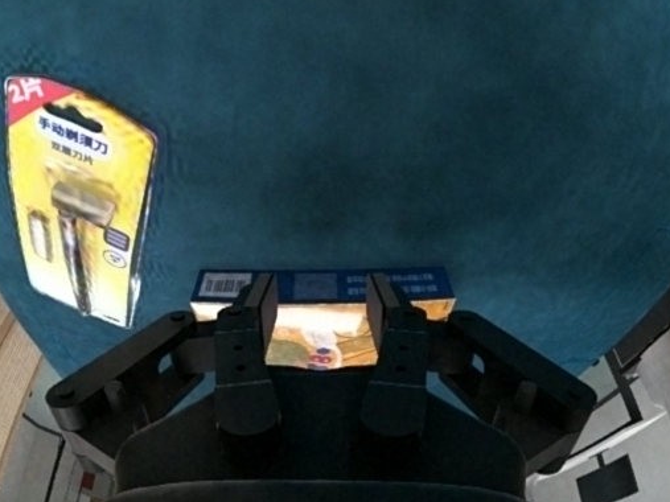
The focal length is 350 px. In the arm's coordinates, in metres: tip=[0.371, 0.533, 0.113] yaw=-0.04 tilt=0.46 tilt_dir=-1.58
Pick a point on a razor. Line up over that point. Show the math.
Razor: pixel (90, 197)
Going straight down, the gripper lands at: (321, 231)
Gap right in the image: about -0.122 m
Gap up in the image: about 0.035 m
Image right, in the arm's axes = (cos(yaw), sin(yaw)) = (cos(-0.04), sin(-0.04)) = (0.999, -0.040)
Image up, in the arm's axes = (-sin(yaw), cos(yaw)) = (0.040, 0.999)
Move = gap right * image right + gap up * image up = -0.122 * (0.999, -0.040) + 0.035 * (0.040, 0.999) = (-0.120, 0.040) m
New position = tip + move = (0.371, 0.533) + (-0.120, 0.040) = (0.251, 0.573) m
Length of the move = sqrt((-0.120)^2 + 0.040^2) = 0.126 m
Lined up to begin with (within 0.02 m)? 0.126 >= 0.02, so no
